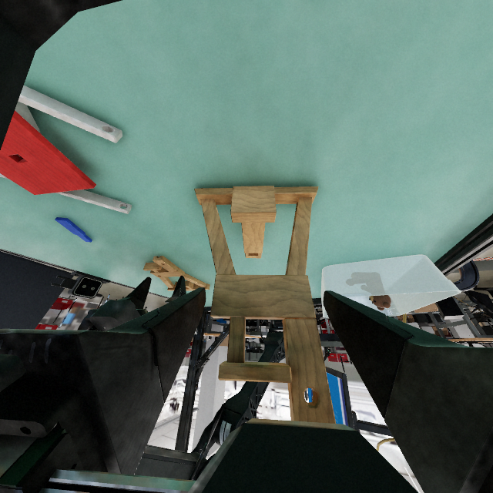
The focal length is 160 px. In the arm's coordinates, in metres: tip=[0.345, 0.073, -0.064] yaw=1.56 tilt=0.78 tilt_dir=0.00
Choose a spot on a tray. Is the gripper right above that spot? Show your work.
Tray: pixel (84, 120)
Spot straight below the gripper: (263, 275)
Offset right in the image: about -0.126 m
Offset up in the image: about 0.070 m
Image right, in the arm's axes = (cos(yaw), sin(yaw)) = (cos(1.56), sin(1.56)) = (0.011, 1.000)
Image up, in the arm's axes = (-sin(yaw), cos(yaw)) = (-1.000, 0.011)
Move = offset right * image right + offset up * image up = -0.126 * (0.011, 1.000) + 0.070 * (-1.000, 0.011) = (-0.071, -0.125) m
New position = tip + move = (0.345, 0.073) + (-0.071, -0.125) = (0.274, -0.052) m
Distance to move = sqrt((-0.071)^2 + (-0.125)^2) = 0.144 m
Lined up (within 0.02 m)? 0.144 >= 0.02, so no
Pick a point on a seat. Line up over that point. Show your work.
Seat: pixel (33, 171)
Spot straight below the gripper: (263, 275)
Offset right in the image: about -0.196 m
Offset up in the image: about 0.040 m
Image right, in the arm's axes = (cos(yaw), sin(yaw)) = (cos(1.56), sin(1.56)) = (0.011, 1.000)
Image up, in the arm's axes = (-sin(yaw), cos(yaw)) = (-1.000, 0.011)
Move = offset right * image right + offset up * image up = -0.196 * (0.011, 1.000) + 0.040 * (-1.000, 0.011) = (-0.042, -0.196) m
New position = tip + move = (0.345, 0.073) + (-0.042, -0.196) = (0.303, -0.123) m
Distance to move = sqrt((-0.042)^2 + (-0.196)^2) = 0.200 m
Already lined up (within 0.02 m)? 0.200 >= 0.02, so no
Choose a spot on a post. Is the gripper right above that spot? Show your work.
Post: pixel (67, 225)
Spot straight below the gripper: (263, 275)
Offset right in the image: about -0.268 m
Offset up in the image: about -0.048 m, after correcting for the viewing angle (in raw pixels, the point is above the landing spot)
Image right, in the arm's axes = (cos(yaw), sin(yaw)) = (cos(1.56), sin(1.56)) = (0.011, 1.000)
Image up, in the arm's axes = (-sin(yaw), cos(yaw)) = (-1.000, 0.011)
Move = offset right * image right + offset up * image up = -0.268 * (0.011, 1.000) + (-0.048) * (-1.000, 0.011) = (0.045, -0.269) m
New position = tip + move = (0.345, 0.073) + (0.045, -0.269) = (0.390, -0.196) m
Distance to move = sqrt(0.045^2 + (-0.269)^2) = 0.273 m
Lined up (within 0.02 m)? 0.273 >= 0.02, so no
